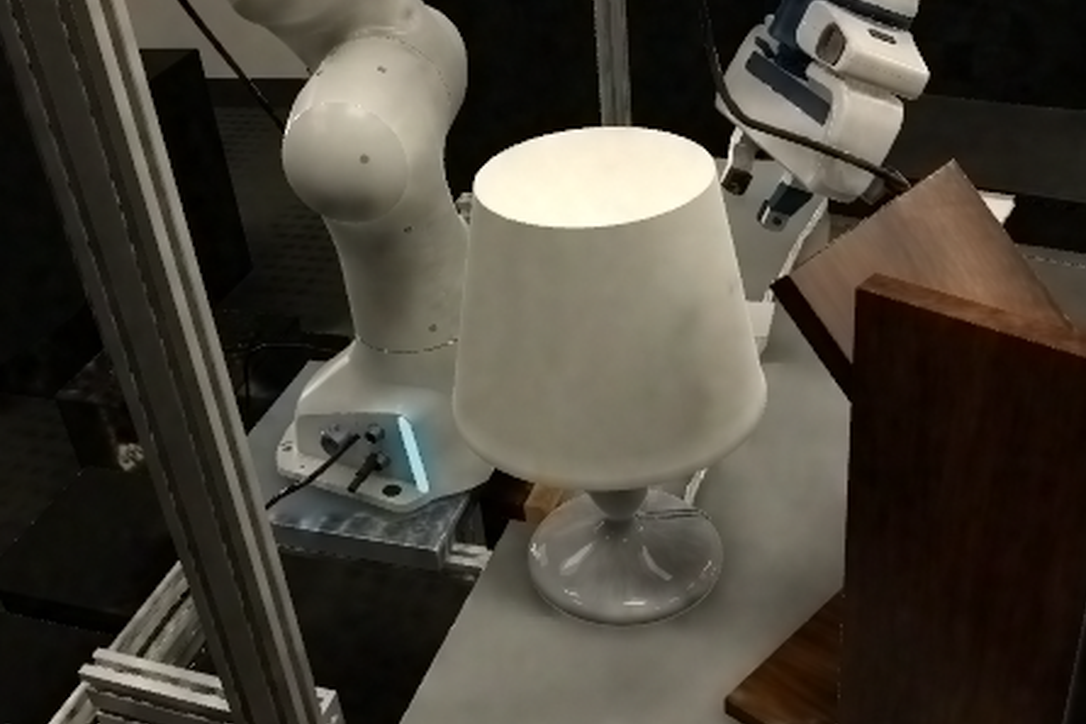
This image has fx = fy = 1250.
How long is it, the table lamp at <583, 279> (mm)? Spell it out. three hundred thirteen millimetres
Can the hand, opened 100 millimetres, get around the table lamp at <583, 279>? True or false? false
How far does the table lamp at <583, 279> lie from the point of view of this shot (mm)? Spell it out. six hundred fifty-five millimetres
